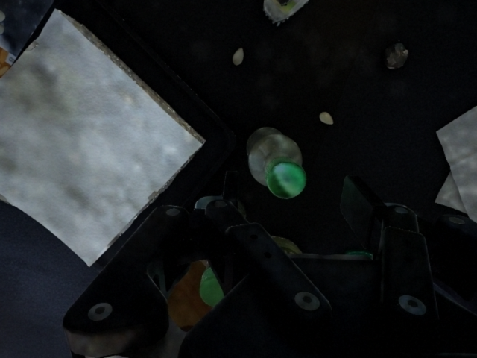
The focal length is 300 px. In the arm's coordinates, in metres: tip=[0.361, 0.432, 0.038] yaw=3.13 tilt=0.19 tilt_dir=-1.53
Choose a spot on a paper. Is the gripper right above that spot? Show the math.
Paper: pixel (451, 196)
Spot straight below the gripper: (282, 174)
Offset right in the picture ≈ 0.231 m
Offset up in the picture ≈ -0.056 m
Picture right, in the arm's axes = (cos(yaw), sin(yaw)) = (cos(3.13), sin(3.13)) = (-1.000, 0.012)
Picture up, in the arm's axes = (-sin(yaw), cos(yaw)) = (-0.012, -1.000)
Move = offset right × picture right + offset up × picture up = 0.231 × (-1.000, 0.012) + (-0.056) × (-0.012, -1.000) = (-0.230, 0.059) m
Target = tip + move = (0.361, 0.432) + (-0.230, 0.059) = (0.131, 0.491) m
Length of the move = √((-0.230)² + 0.059²) = 0.237 m
Lined up (within 0.02 m)? 0.237 ≥ 0.02, so no
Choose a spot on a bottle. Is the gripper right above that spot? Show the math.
Bottle: pixel (260, 148)
Spot straight below the gripper: (282, 174)
Offset right in the picture ≈ -0.011 m
Offset up in the picture ≈ 0.008 m
Picture right, in the arm's axes = (cos(yaw), sin(yaw)) = (cos(3.13), sin(3.13)) = (-1.000, 0.012)
Picture up, in the arm's axes = (-sin(yaw), cos(yaw)) = (-0.012, -1.000)
Move = offset right × picture right + offset up × picture up = -0.011 × (-1.000, 0.012) + 0.008 × (-0.012, -1.000) = (0.011, -0.008) m
Target = tip + move = (0.361, 0.432) + (0.011, -0.008) = (0.372, 0.424) m
Length of the move = √(0.011² + (-0.008)²) = 0.014 m
Lined up (within 0.02 m)? 0.014 < 0.02, so yes
